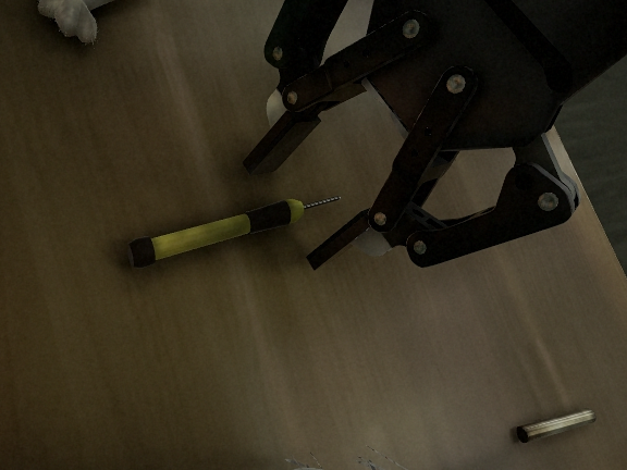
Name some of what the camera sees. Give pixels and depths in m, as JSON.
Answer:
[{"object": "shiny grey cylinder", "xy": [535, 429], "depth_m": 0.272}, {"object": "yellow black screwdriver", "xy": [146, 250], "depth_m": 0.194}]

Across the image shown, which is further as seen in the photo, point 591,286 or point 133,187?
point 591,286

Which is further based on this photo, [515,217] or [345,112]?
[345,112]

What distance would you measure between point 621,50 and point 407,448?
0.607ft

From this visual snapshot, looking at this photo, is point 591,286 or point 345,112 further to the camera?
point 591,286

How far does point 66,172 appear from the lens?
0.658ft

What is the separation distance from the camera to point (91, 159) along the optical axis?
207 mm

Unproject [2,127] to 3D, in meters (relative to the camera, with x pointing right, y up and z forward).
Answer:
(-0.123, 0.043, 0.194)

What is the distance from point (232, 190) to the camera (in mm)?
235

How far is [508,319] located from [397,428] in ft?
0.347

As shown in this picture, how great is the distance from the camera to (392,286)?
0.866 ft

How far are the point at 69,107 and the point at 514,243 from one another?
267 mm

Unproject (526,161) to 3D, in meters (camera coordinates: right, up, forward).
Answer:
(0.073, 0.025, 0.172)

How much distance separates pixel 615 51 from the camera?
0.487 feet

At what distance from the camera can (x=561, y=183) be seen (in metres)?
0.166

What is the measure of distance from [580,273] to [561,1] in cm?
26.0

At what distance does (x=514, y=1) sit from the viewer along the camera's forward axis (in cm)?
13.6

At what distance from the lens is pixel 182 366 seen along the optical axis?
199 mm
